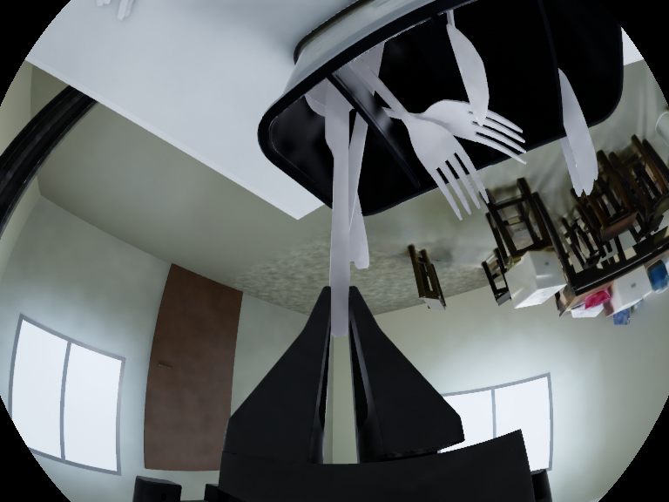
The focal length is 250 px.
(1) nearer the camera? the plastic knife near (586, 171) or the white spoon near (479, 109)
Use a full sentence.
Solution: From the camera's viewpoint, the closer of the plastic knife near (586, 171) and the white spoon near (479, 109) is the white spoon.
(2) How far does the camera sit from the plastic fork near (422, 139) (millimetres)? Use a full sentence.
Solution: The plastic fork near (422, 139) is at a depth of 114 mm.
(3) Which one's further back, the white plastic utensil near (364, 263) or the white fork near (450, 116)? Use a full sentence.
Solution: Of the pair the white plastic utensil near (364, 263) and the white fork near (450, 116), the one farther out is the white plastic utensil.
(4) Quick one: depth of point (355, 256) (millimetres)? Tell me briefly.
Solution: Point (355, 256) sits 142 mm from the camera.
(5) How much distance lies between the white spoon near (479, 109) and point (395, 115), point to point (millimetres)? Use a full sentence.
Solution: The segment joining the white spoon near (479, 109) and point (395, 115) has a length of 87 mm.
(6) Estimate the distance that separates point (527, 71) and the plastic knife near (586, 171). Give it in millimetres. Use a full sentence.
Solution: The estimated distance from the plastic knife near (586, 171) to point (527, 71) is 59 mm.
